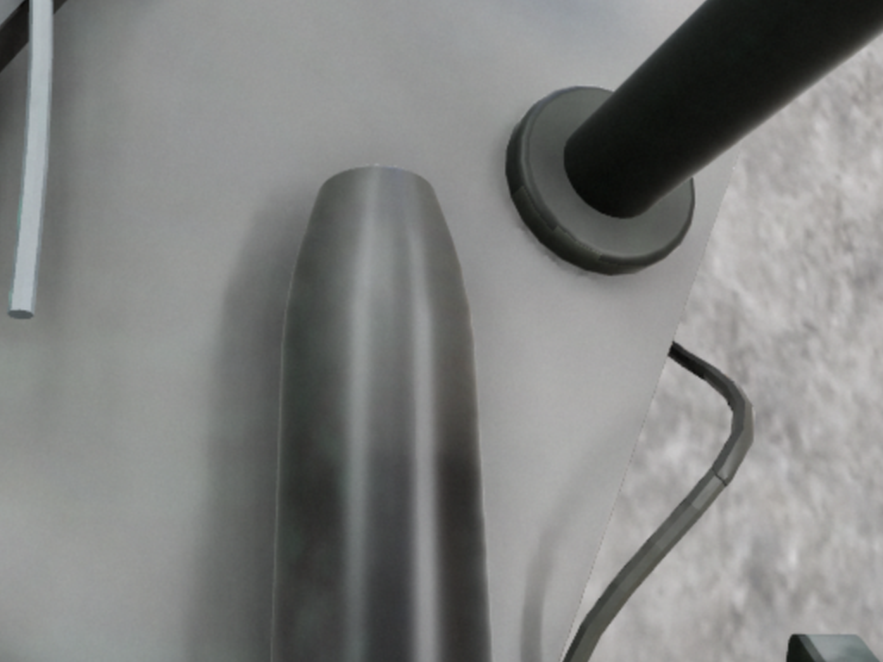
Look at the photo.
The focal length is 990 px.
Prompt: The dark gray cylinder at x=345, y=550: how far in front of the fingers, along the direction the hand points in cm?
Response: 4.1 centimetres.

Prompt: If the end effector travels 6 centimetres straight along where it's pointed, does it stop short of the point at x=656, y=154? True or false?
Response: True.

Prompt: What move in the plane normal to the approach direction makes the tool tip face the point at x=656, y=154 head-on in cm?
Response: 6.3 centimetres right, 4.4 centimetres up.

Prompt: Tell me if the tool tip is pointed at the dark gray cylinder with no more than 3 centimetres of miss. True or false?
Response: True.

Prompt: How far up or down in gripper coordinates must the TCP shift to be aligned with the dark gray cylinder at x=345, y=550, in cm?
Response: 1.2 centimetres down.

